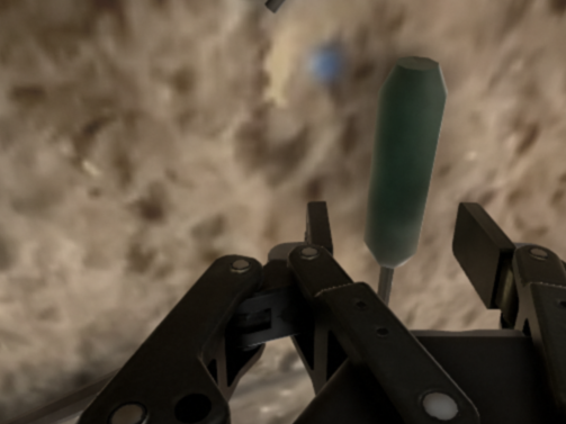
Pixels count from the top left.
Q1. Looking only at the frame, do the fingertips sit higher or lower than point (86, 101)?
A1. Lower.

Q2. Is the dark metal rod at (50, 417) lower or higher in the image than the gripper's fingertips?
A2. Lower.

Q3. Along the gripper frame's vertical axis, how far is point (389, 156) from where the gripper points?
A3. Up: 0.024m.

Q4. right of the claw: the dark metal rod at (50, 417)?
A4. No.

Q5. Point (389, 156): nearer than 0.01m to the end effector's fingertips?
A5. No.

